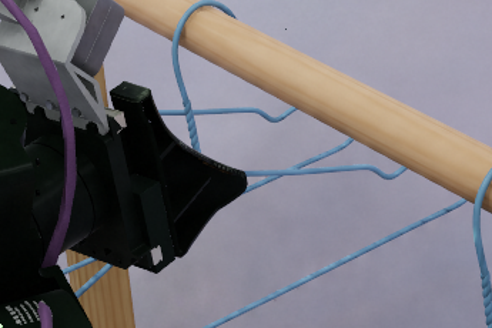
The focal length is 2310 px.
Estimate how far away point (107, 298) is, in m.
1.60
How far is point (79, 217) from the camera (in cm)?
118.1
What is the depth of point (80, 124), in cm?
118.5
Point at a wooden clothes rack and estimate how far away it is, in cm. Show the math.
Pixel: (438, 150)
Edge pixels: (327, 125), (351, 77)
Apparent span = sqrt((351 - 327)^2 + (125 - 77)^2) = 54 px
Real span: about 2.9 cm
Distance from the camera = focal length * real span / apparent span = 2310 * 2.9 / 54 = 124.1 cm
